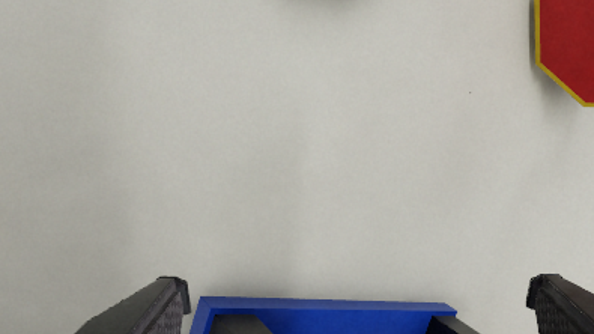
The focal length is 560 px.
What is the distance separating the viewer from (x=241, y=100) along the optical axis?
0.161m

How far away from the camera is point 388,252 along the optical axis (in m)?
0.211

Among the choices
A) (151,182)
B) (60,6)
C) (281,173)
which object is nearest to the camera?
(60,6)

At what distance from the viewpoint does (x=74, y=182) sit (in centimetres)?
14.4

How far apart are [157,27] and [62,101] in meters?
0.029

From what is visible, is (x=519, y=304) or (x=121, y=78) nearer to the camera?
(x=121, y=78)

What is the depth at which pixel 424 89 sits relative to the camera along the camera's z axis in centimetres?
19.6

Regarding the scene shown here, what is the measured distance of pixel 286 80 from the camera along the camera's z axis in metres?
0.167

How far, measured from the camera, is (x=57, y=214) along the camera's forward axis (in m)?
0.144

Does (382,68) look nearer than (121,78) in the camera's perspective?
No

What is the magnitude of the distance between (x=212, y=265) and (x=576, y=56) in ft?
0.506

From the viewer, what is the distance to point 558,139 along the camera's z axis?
0.812ft

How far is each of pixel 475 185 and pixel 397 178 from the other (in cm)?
4.4

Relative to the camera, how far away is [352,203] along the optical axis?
194mm

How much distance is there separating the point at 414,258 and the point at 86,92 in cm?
13.6

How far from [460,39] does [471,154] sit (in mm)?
46

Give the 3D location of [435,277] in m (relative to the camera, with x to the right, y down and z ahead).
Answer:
(0.058, 0.046, 0.230)

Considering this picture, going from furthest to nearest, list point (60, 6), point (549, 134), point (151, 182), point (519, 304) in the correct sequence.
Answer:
point (519, 304) > point (549, 134) > point (151, 182) > point (60, 6)

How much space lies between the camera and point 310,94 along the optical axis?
17.2cm

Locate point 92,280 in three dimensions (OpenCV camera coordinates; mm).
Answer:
(-54, 30, 154)

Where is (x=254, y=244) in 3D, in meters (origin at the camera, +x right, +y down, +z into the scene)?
(-0.013, 0.024, 0.178)

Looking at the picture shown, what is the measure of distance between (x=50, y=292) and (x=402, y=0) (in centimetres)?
13.3
